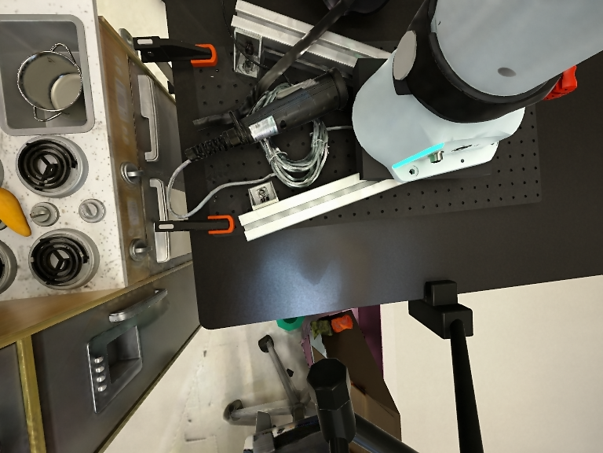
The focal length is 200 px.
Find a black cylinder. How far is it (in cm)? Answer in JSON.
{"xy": [308, 106], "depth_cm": 28.6}
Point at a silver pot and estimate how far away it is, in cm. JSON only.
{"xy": [55, 90], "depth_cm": 49.5}
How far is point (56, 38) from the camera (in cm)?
46.8
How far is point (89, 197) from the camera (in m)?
0.45
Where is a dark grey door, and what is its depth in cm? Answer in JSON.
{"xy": [75, 384], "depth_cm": 34.5}
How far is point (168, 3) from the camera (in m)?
0.33
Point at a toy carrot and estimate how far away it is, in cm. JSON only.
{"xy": [16, 213], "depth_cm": 42.2}
